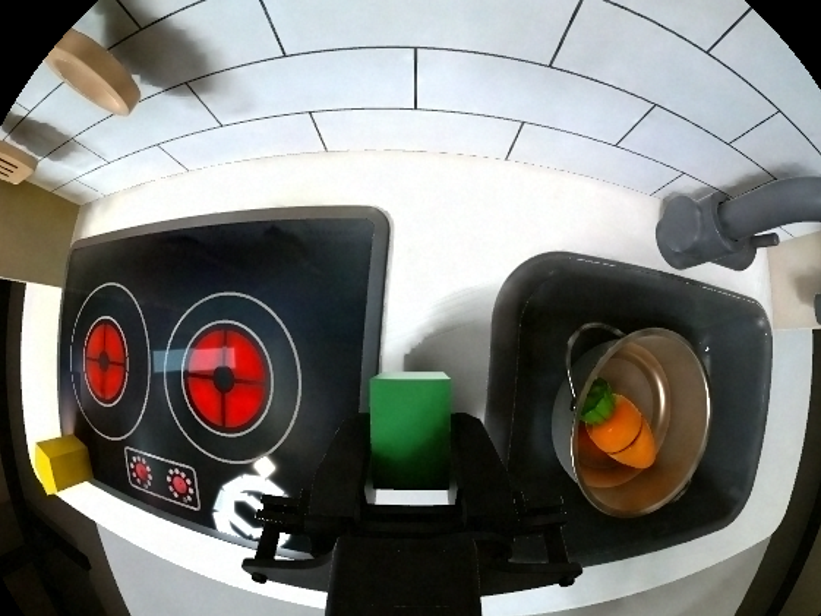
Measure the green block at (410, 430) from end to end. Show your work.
Physical size ≈ 4.3 cm
Edges: (410, 371), (410, 490)
Apparent size = 490 - 371 = 119 px
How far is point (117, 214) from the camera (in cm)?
15.2
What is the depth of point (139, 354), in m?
0.148
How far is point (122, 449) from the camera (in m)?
0.148
